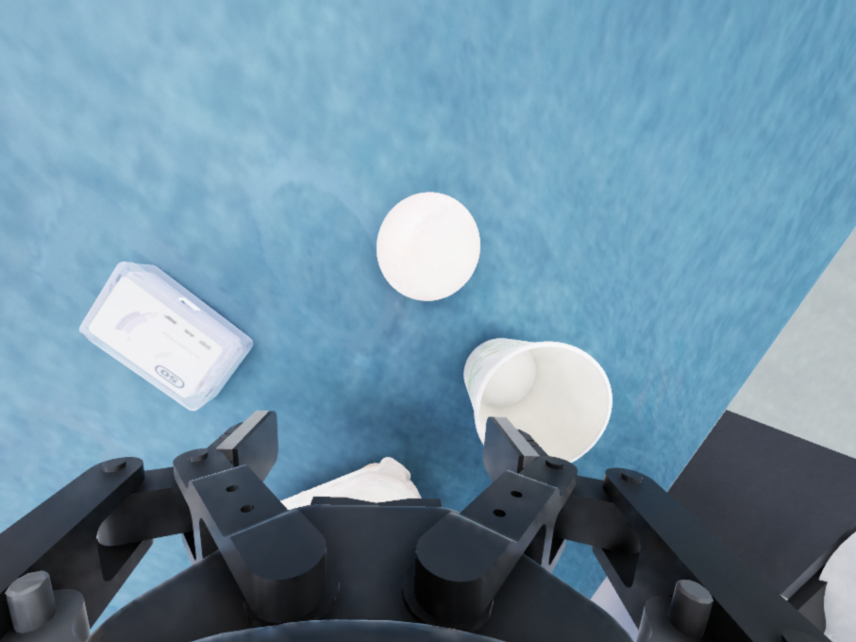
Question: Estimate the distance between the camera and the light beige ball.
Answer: 192 millimetres

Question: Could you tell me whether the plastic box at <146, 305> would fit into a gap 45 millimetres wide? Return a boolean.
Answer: false

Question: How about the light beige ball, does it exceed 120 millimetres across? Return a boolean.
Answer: false

